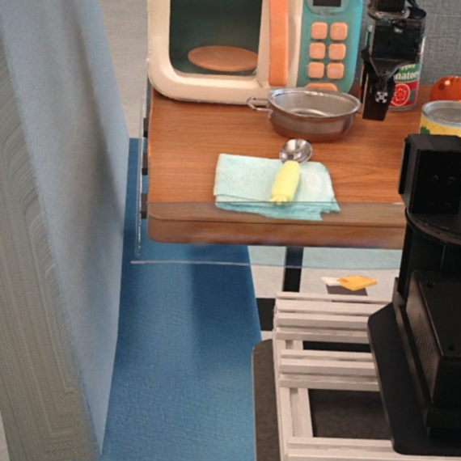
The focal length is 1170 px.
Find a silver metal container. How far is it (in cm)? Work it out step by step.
Pixel: (295, 119)
Edge pixels: (251, 108), (354, 118)
Apparent size = √((354 − 251)² + (118 − 108)²) = 103 px
Real size ≈ 10.9 cm
Distance from the camera = focal length × real size ÷ apparent size = 1170 × 10.9 ÷ 103 = 123.8 cm
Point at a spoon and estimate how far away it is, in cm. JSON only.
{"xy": [279, 192], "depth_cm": 104.1}
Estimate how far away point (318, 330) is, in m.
0.887
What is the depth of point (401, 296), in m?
0.849
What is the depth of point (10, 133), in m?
0.888
